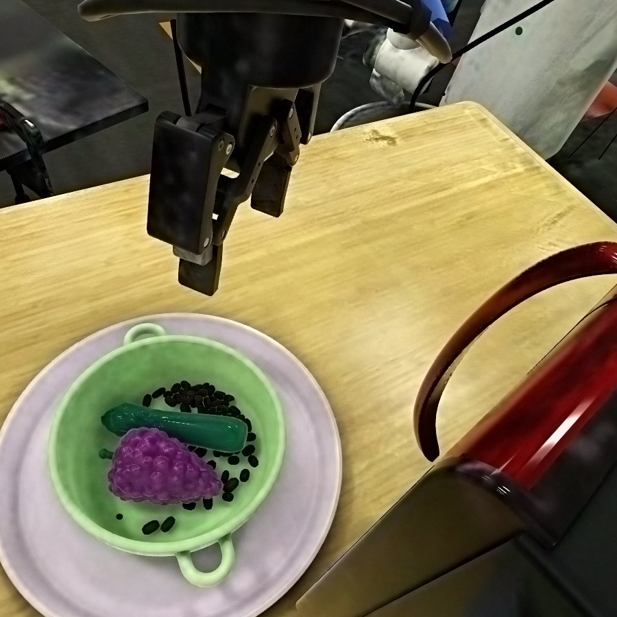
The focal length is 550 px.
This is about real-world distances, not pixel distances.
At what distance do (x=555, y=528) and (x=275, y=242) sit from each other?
470 mm

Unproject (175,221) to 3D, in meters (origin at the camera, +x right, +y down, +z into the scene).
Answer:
(-0.059, -0.039, 0.246)

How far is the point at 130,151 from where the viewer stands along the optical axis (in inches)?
72.38

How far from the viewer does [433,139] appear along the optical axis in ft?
2.409

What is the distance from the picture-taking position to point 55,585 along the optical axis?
0.357 metres

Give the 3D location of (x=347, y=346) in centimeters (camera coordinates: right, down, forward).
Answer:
(3.6, 3.5, 50.9)

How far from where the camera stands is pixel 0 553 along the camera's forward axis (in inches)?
13.56

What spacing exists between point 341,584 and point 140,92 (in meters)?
2.109

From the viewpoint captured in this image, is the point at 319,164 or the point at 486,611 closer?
the point at 486,611

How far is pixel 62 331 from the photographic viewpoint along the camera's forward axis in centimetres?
47.1

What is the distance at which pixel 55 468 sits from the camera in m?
0.346

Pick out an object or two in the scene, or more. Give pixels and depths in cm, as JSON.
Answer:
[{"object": "purple toy fruit", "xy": [182, 480], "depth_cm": 37.1}]

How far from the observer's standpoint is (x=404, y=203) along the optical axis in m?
0.645

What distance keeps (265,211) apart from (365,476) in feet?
0.731

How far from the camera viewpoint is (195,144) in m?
0.224

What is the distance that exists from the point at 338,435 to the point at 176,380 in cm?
13.8

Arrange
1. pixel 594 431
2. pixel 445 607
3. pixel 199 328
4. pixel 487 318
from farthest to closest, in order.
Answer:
pixel 199 328
pixel 487 318
pixel 445 607
pixel 594 431

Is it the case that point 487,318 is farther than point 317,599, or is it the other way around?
point 317,599
